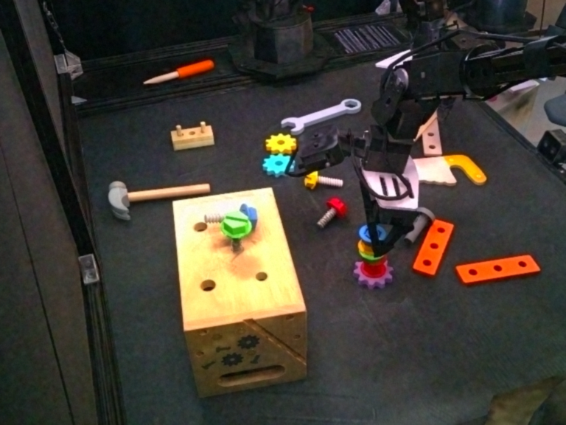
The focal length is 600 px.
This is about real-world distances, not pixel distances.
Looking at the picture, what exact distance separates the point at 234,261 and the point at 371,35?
34.28 inches

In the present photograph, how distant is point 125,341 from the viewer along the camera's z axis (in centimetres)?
75.3

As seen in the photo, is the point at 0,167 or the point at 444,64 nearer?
the point at 0,167

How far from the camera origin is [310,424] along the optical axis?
2.178 ft

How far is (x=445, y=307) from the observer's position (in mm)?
782

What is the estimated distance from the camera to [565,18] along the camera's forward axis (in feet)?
3.598

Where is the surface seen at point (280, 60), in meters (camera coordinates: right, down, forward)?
(-0.005, -0.299, 1.186)

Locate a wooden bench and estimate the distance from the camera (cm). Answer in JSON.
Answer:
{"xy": [231, 343], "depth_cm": 63.2}

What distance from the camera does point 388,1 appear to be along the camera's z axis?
1.396 m

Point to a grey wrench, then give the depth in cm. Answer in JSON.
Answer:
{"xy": [320, 114], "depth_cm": 111.1}

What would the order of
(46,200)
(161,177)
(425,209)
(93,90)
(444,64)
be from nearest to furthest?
(444,64) < (46,200) < (425,209) < (161,177) < (93,90)

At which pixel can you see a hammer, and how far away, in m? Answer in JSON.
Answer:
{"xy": [119, 190], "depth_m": 0.936}

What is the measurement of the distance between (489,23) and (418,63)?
2.915 feet

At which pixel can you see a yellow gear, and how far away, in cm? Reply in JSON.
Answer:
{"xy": [273, 146], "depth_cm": 104.0}

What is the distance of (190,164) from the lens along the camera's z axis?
1.021m

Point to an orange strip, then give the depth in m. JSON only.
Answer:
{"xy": [482, 276], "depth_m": 0.812}

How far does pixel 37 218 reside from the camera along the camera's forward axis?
1.863 feet

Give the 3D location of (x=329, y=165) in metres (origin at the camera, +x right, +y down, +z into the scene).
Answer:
(0.051, -0.051, 0.658)

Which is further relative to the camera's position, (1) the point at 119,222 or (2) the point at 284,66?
(2) the point at 284,66

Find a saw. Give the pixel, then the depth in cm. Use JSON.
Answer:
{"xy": [434, 173], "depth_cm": 98.0}

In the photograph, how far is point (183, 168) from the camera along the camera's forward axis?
101.4 centimetres

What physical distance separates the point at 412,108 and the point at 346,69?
626 mm

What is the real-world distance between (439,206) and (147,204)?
0.455 metres
